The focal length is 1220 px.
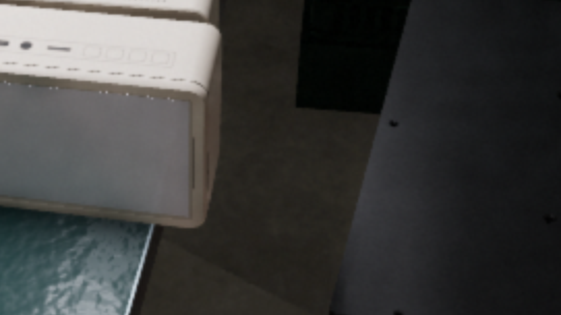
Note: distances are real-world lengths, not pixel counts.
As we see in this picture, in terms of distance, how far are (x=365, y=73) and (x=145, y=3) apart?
3.906ft

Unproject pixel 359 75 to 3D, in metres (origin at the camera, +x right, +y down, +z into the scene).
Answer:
(0.114, -0.120, 1.809)

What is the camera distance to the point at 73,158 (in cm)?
62.5

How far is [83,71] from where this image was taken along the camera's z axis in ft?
1.931

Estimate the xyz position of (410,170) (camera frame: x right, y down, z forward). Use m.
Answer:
(0.128, 0.013, 1.235)

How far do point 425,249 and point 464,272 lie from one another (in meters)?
0.042

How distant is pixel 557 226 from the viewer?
1189 mm

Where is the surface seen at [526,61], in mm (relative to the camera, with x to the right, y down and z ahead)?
(267, -106, 1371)

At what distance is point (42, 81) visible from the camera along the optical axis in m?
0.589

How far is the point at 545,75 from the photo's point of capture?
135.4 cm

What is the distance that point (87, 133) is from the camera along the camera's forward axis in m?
0.612

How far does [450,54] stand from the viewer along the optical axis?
4.505ft

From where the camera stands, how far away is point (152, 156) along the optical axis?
61.8 cm

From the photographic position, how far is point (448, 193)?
121.4 cm
